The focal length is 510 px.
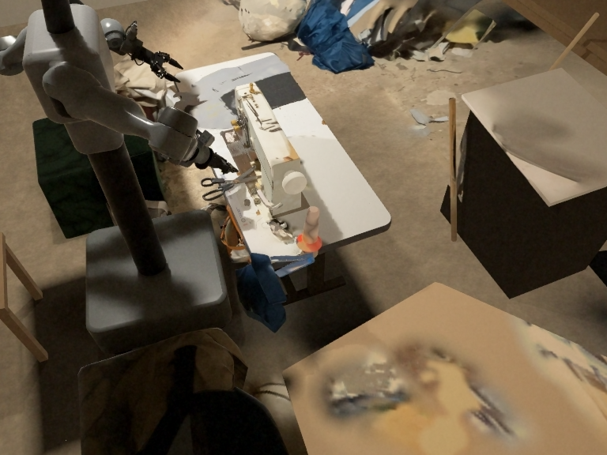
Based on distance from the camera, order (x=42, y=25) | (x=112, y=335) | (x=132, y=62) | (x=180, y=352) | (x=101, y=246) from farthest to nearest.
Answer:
(x=132, y=62) > (x=101, y=246) > (x=112, y=335) > (x=180, y=352) > (x=42, y=25)

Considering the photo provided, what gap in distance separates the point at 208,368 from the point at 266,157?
2.540ft

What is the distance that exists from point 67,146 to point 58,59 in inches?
52.50

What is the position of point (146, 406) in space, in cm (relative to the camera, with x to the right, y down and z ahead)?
(-53.7, 61.2, 173.2)

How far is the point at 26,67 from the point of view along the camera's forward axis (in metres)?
1.33

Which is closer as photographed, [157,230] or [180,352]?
[180,352]

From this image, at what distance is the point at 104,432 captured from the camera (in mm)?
1722

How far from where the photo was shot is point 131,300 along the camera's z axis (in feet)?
7.02

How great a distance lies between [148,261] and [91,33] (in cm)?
101.1

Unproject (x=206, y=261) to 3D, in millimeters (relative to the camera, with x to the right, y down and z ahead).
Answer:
(-434, 154, 2270)

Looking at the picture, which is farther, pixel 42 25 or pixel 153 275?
pixel 153 275

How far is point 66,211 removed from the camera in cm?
255.9

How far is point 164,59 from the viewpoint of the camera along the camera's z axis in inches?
78.42

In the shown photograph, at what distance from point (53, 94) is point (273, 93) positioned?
42.45 inches

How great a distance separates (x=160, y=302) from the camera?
84.06 inches

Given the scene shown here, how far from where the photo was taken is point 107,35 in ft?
5.97

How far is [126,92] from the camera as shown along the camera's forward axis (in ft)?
9.48

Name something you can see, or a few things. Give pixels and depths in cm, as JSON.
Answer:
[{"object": "dark blue cloth", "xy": [259, 282], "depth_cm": 160.3}, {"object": "cream sewing machine", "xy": [265, 148], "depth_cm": 163.3}, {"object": "dark grey scissors", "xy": [227, 186], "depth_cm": 183.7}, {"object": "orange trimmed bag", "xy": [239, 249], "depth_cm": 177.8}]
